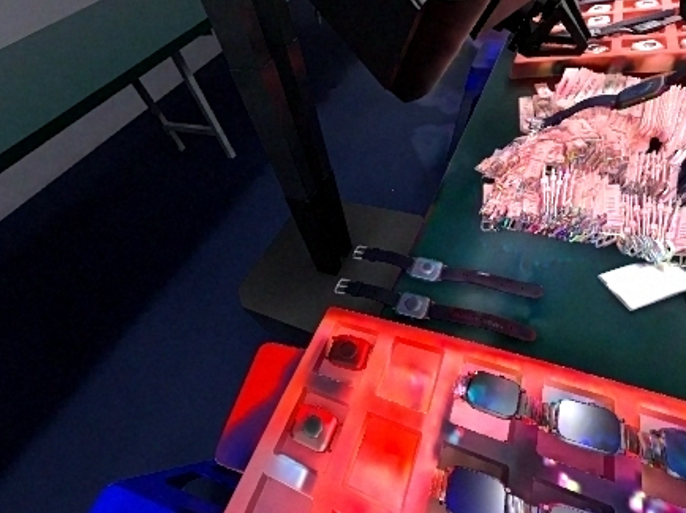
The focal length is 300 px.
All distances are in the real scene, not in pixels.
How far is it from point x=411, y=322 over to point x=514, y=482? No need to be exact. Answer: 19 cm
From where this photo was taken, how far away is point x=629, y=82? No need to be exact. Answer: 54 cm
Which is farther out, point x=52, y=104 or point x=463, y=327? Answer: point x=52, y=104
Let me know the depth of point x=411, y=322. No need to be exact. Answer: 37 cm
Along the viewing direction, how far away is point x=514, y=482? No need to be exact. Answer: 21 cm
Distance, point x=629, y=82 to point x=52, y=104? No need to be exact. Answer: 163 cm
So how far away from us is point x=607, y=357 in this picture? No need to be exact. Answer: 30 cm
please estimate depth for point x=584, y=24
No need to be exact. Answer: 48 cm
